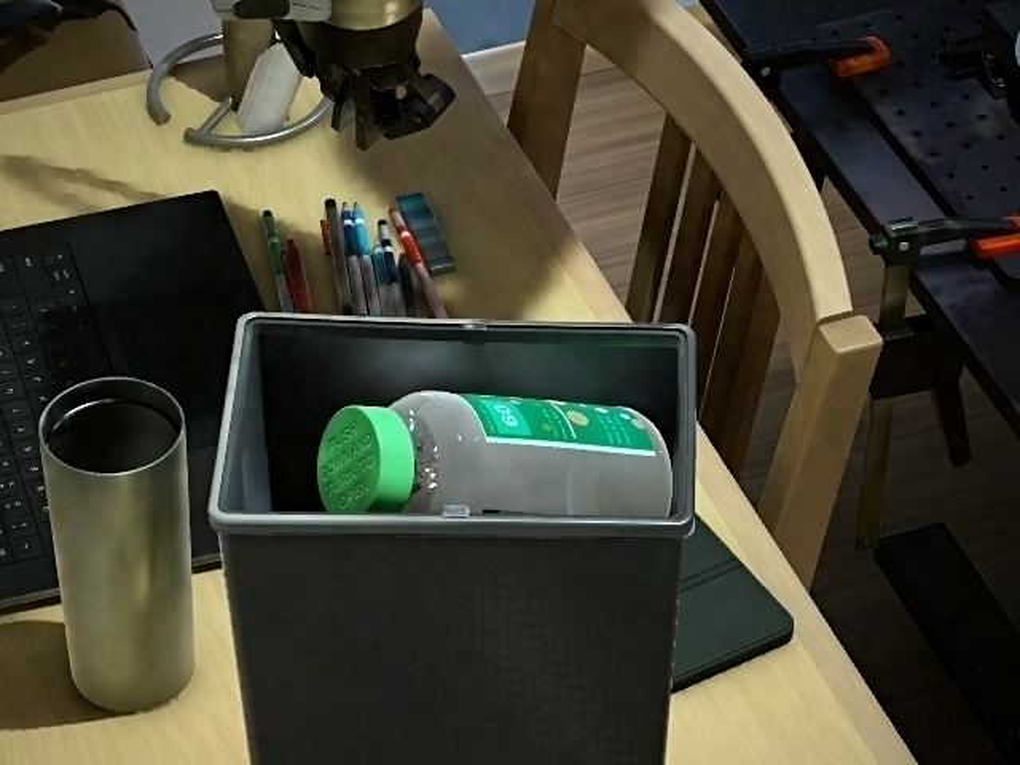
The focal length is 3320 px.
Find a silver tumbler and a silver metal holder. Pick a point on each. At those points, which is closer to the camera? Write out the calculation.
Silver tumbler: pixel (129, 550), depth ≈ 181.1 cm
Silver metal holder: pixel (239, 142), depth ≈ 229.3 cm
Comparison: 181.1 < 229.3
Answer: silver tumbler
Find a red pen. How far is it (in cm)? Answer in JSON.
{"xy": [295, 281], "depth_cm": 217.5}
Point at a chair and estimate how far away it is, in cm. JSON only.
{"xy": [761, 158], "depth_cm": 212.3}
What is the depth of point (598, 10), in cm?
227.9
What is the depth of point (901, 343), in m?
2.200
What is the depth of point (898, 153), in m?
2.263
